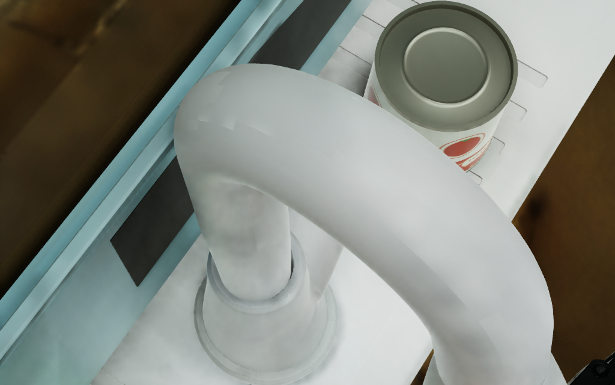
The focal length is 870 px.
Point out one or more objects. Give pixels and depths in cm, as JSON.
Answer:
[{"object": "grey faucet spout", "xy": [224, 126], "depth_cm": 13.2}]

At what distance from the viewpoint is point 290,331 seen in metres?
0.280

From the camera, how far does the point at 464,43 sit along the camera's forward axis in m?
0.306

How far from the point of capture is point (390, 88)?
0.982ft

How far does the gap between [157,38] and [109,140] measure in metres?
0.025

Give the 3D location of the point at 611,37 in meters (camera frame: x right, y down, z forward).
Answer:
(0.125, -0.064, 0.360)

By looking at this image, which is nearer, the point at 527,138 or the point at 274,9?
the point at 274,9

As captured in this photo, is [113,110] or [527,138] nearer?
[113,110]

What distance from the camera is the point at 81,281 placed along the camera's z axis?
0.638 feet

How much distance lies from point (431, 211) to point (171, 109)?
0.075 metres

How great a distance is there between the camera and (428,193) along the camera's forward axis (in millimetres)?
120

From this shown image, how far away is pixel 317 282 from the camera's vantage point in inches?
11.07

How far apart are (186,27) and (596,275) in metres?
0.298

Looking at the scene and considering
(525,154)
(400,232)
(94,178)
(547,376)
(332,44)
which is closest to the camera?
(400,232)

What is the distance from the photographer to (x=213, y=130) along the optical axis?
0.441ft

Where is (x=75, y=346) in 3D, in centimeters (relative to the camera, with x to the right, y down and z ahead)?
(-5.9, 3.9, 22.1)

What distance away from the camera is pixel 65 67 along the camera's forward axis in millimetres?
184

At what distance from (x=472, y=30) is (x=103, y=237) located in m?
0.170
